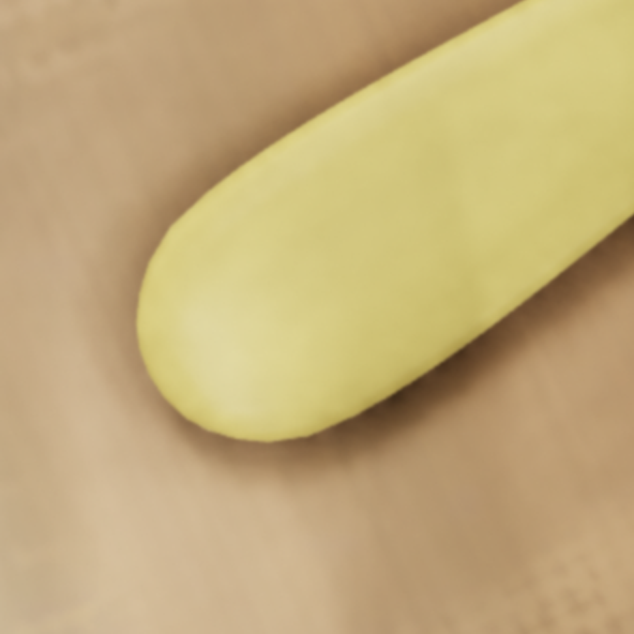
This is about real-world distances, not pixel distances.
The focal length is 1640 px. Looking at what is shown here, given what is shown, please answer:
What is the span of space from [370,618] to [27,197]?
4.5 centimetres

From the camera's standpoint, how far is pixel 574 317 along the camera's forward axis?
0.138 metres

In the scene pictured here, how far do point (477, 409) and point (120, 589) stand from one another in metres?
0.033

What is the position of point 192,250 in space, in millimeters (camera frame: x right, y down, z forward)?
(-10, -5, 132)

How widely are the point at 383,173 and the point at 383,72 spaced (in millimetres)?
11

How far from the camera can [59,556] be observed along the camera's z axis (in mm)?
136

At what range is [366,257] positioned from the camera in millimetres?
132

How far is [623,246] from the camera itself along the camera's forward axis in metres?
0.138

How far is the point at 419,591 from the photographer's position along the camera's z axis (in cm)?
13.7

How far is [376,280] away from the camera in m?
0.132

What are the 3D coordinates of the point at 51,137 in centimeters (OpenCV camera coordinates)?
(-2.2, -1.5, 13.8)

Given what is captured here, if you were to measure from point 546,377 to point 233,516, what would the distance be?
0.029 meters

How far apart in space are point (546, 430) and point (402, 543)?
15 mm

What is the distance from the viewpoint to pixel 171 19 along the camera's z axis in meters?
0.138

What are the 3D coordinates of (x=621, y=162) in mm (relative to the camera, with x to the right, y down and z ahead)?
(24, -12, 132)

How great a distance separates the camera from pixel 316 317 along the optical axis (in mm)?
131

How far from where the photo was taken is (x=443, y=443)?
13.7cm
